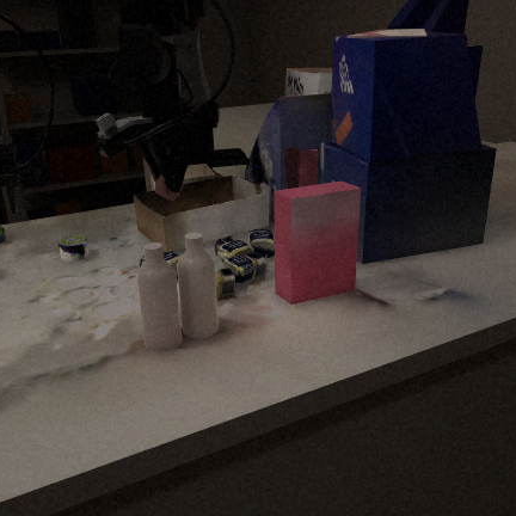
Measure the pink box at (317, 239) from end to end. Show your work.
True span: about 13.9 cm
Endpoints: (317, 185), (318, 298)
Span in pixels = sqrt((318 - 317)^2 + (298 - 185)^2) = 113 px
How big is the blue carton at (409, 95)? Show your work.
True span: about 18.4 cm
Endpoints: (331, 99), (473, 93)
Span in pixels = sqrt((473 - 331)^2 + (99 - 93)^2) = 142 px
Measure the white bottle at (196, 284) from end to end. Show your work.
True span: about 11.6 cm
Endpoints: (193, 233), (200, 338)
Span in pixels = sqrt((200 - 193)^2 + (338 - 233)^2) = 105 px
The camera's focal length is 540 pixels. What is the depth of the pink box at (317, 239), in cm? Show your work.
Distance from the camera = focal length * true span / span in pixels = 540 * 13.9 / 113 = 66.4 cm
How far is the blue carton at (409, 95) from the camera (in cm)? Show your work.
Distance from the camera = focal length * true span / span in pixels = 540 * 18.4 / 142 = 70.0 cm
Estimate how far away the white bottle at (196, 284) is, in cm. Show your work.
Distance from the camera = focal length * true span / span in pixels = 540 * 11.6 / 105 = 59.7 cm
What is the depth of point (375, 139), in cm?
66.7
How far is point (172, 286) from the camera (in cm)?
54.2
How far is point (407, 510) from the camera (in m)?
0.701
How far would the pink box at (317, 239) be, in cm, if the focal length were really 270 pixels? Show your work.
Distance from the camera = focal length * true span / span in pixels = 270 * 13.9 / 113 = 33.2 cm
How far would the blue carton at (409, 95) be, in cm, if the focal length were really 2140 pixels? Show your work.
Distance from the camera = focal length * true span / span in pixels = 2140 * 18.4 / 142 = 277.3 cm
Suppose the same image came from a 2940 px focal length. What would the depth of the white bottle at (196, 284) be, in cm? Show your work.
Distance from the camera = focal length * true span / span in pixels = 2940 * 11.6 / 105 = 324.8 cm
